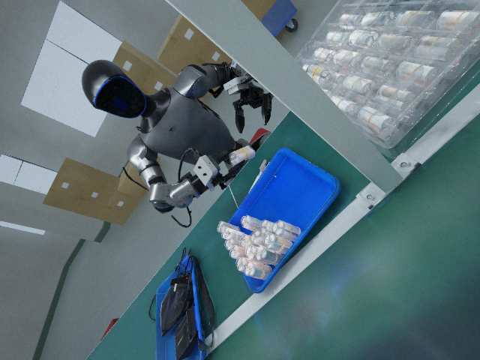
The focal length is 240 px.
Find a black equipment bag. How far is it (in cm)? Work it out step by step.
Position in the image: (176, 307)
Edges: (165, 335), (192, 262)
Apparent size = sqrt((192 - 165)^2 + (335 - 262)^2) = 78 px
Physical size ≈ 25.8 cm
Distance = focal length * physical size / apparent size = 240 * 25.8 / 78 = 79.4 cm
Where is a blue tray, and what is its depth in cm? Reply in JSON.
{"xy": [286, 190], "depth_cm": 65.7}
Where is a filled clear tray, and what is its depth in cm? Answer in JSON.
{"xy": [472, 54], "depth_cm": 39.2}
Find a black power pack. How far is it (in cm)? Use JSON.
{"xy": [186, 329], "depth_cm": 68.9}
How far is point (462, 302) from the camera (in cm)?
32.9
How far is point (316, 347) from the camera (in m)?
0.448
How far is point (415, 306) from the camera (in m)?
0.365
